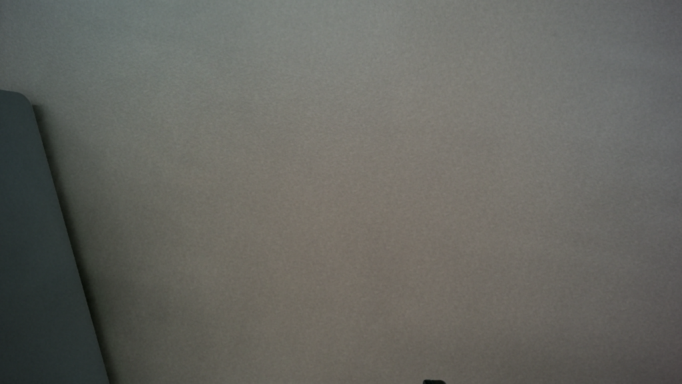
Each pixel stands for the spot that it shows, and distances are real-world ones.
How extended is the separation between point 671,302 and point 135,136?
15.75 inches

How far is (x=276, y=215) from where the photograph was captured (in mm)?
381

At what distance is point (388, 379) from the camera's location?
380 millimetres

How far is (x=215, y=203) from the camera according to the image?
38.5 cm

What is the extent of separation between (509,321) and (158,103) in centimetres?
30.0

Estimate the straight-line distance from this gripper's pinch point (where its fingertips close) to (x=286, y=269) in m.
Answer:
0.224

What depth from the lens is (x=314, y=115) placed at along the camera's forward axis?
37.4cm

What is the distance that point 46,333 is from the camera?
343 millimetres

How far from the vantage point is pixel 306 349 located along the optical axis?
1.262ft

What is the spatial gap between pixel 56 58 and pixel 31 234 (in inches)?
5.30

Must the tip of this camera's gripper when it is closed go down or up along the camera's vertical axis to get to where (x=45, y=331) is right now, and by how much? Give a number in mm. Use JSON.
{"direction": "down", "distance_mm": 29}

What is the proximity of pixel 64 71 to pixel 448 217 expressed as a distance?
1.000 feet

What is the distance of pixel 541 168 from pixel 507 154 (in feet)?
0.083

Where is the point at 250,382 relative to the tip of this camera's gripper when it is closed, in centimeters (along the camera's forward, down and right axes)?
(23.1, 8.1, -4.8)

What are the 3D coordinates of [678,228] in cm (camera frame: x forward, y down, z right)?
(35.5, 2.5, 23.1)

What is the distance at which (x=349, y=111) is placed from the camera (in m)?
0.371

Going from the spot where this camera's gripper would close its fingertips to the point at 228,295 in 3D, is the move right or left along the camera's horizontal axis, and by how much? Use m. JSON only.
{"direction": "left", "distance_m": 0.065}

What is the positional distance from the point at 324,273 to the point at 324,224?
0.119ft

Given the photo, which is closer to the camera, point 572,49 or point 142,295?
point 572,49

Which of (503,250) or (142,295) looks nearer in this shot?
(503,250)

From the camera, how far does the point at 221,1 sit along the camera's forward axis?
0.375m

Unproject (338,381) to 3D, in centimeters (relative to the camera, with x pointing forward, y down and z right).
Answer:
(38.4, 14.0, -0.2)

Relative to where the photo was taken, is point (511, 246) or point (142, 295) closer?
point (511, 246)

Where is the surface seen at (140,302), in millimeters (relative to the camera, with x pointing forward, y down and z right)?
(395, 84, -152)

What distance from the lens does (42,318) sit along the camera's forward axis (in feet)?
1.124
